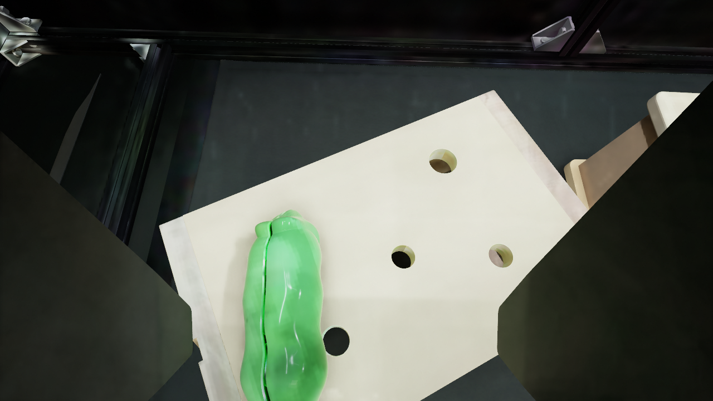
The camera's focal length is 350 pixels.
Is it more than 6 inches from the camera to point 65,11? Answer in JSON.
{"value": true}

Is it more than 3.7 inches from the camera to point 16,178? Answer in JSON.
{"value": false}

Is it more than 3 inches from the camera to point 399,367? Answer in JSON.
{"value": true}

